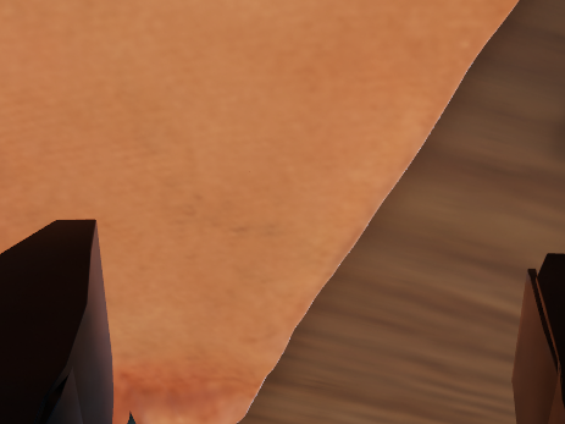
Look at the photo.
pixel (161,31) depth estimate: 21.4 cm.
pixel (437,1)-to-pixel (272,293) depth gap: 4.7 cm.
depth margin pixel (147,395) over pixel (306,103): 5.0 cm.
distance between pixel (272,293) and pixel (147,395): 4.4 cm.
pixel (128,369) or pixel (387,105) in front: Pixel (387,105).
